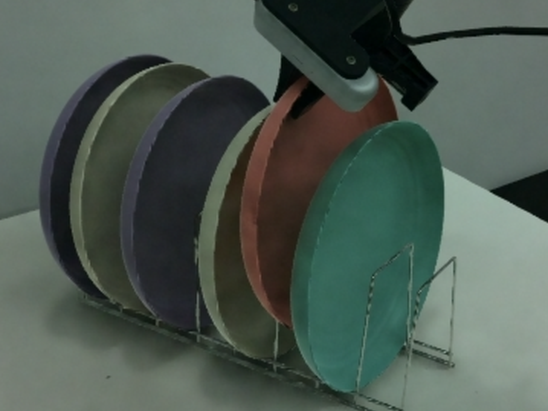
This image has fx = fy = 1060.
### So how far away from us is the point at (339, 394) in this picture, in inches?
31.1 in

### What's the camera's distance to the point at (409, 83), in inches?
26.2 in

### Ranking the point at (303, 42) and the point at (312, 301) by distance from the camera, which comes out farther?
the point at (312, 301)

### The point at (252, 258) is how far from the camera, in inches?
27.3 in

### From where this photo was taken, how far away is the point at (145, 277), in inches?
31.8 in

